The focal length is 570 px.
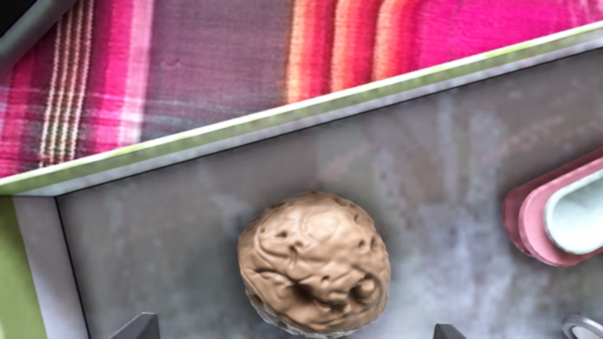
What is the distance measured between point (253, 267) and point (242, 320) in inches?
1.23

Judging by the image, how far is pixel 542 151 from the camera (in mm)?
138

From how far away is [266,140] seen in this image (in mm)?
140

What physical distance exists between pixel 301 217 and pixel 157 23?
68 mm

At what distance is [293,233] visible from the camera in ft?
0.360

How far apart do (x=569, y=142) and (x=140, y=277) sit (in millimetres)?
109

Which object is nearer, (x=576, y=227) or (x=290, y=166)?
(x=576, y=227)

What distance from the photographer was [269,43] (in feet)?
0.472

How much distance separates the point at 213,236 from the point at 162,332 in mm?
26

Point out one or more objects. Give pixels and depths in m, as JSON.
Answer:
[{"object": "brown walnut", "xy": [338, 259], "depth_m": 0.109}]

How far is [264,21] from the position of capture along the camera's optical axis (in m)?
0.144

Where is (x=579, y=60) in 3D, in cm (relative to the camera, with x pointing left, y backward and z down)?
(-6.8, -13.9, -2.7)

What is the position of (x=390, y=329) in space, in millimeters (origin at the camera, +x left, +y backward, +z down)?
(-21, -137, 38)

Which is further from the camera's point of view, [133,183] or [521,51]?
[133,183]

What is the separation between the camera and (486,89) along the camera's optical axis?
139mm

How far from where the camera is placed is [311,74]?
0.469ft

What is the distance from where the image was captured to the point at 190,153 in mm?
128
